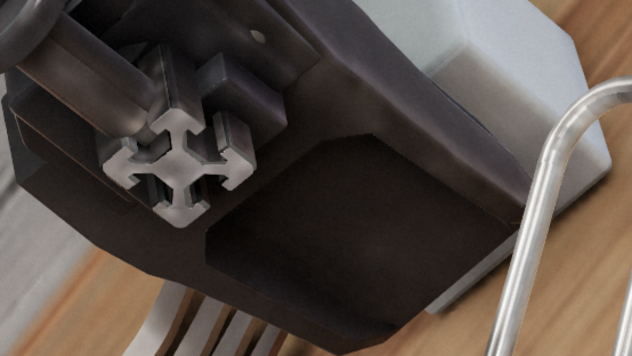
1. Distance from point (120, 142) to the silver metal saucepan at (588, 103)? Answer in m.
Around 0.042 m
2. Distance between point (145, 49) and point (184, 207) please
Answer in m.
Around 0.014 m
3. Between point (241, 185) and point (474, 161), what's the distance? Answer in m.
Around 0.023 m
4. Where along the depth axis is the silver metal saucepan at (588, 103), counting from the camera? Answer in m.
Around 0.440 m
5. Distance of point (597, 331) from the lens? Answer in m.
Around 0.479 m
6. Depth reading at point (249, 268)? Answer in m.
Around 0.462 m
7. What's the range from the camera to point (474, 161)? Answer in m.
Around 0.459 m
